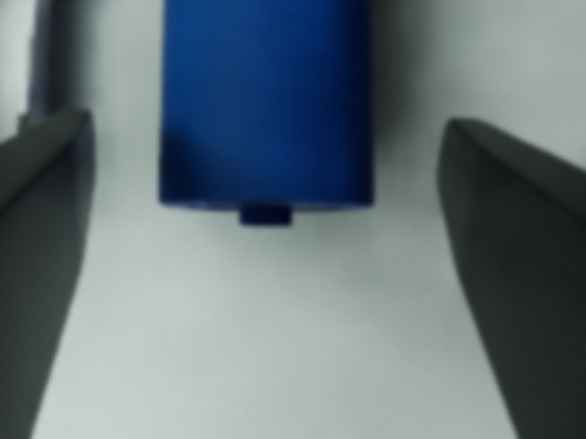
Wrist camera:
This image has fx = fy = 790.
Using depth, how far is point (474,186) from point (575,417)?

1.1 in

I need to know which of point (451,73) and point (177,142) is farther from the camera.
[A] point (451,73)
[B] point (177,142)

A

How far back from the lens is point (561,134)?
[A] 12.2 in
[B] 2.7 in
[C] 5.7 in

C

